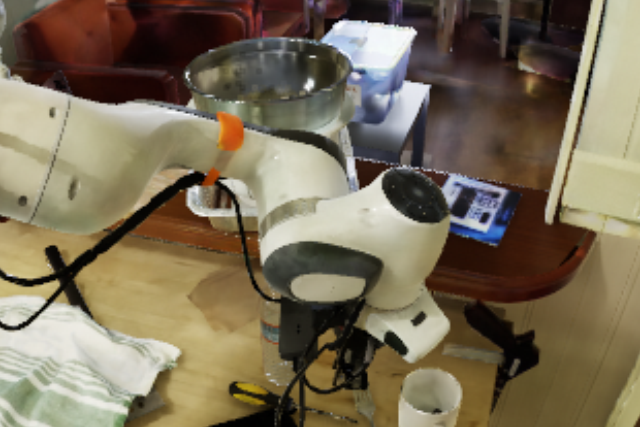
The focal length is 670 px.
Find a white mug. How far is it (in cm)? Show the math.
Position in the image: (411, 411)
Opposite edges: (398, 405), (457, 416)
Size in pixels = √((457 − 398)² + (416 − 405)²) = 60 px
True size ≈ 8.1 cm
Depth = focal length × true size / size in pixels = 670 × 8.1 / 60 = 90.5 cm
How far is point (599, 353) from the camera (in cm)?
122.7
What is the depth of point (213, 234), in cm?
105.3
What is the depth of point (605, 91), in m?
0.898
